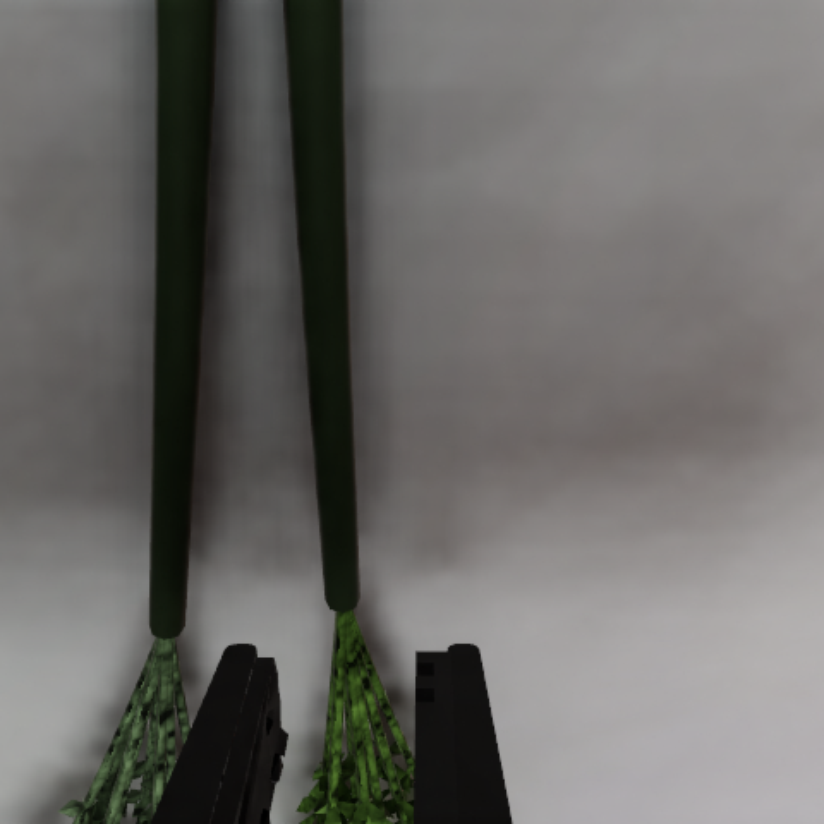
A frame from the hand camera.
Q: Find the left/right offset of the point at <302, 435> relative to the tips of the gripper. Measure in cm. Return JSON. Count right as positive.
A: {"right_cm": -0.7}
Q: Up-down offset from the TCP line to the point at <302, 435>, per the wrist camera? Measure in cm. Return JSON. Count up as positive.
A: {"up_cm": 2.8}
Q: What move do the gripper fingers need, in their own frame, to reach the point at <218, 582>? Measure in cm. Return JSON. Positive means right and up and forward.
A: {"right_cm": -2.1, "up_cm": 0.1, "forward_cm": 2.3}
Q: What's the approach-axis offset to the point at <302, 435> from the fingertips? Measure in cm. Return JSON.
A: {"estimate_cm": 1.5}
